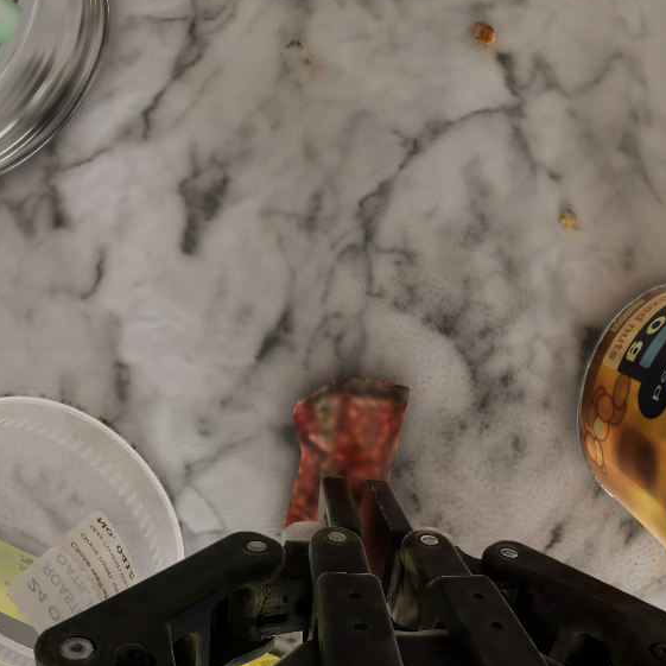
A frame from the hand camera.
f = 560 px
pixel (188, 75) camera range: 16.0 cm
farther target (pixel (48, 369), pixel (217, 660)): pixel (48, 369)
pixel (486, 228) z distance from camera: 17.1 cm
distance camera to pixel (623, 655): 8.5 cm
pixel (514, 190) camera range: 16.9 cm
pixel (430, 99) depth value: 16.4 cm
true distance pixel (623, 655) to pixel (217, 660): 8.3 cm
